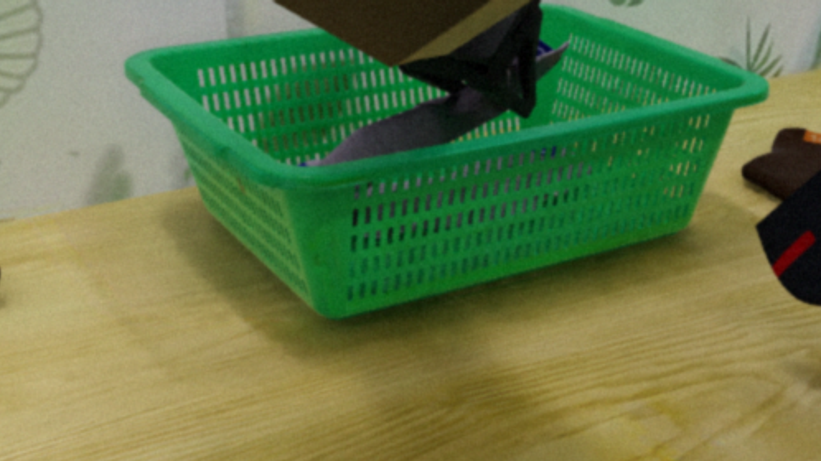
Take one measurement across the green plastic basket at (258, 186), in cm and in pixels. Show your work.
True span ≈ 34.9 cm
Edges: (198, 189), (730, 123)
Span in the image = √((730 − 198)² + (189 − 123)²) = 536 px
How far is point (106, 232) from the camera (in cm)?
80.0
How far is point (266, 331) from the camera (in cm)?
68.2
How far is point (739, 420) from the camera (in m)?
0.610
